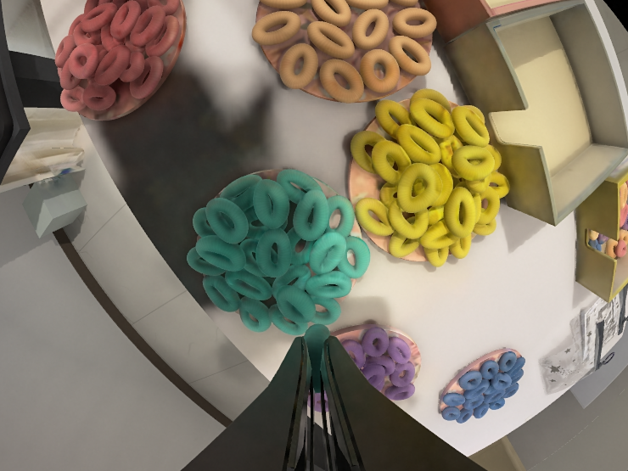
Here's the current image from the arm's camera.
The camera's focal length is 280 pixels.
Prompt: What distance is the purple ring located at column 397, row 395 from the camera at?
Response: 20.2 centimetres

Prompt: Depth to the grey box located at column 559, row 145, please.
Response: 14.2 centimetres

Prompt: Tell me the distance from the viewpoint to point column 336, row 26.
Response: 11.9 centimetres

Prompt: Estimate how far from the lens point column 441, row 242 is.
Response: 14.8 centimetres

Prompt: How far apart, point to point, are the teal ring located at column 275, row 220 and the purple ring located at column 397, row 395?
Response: 17.8 centimetres

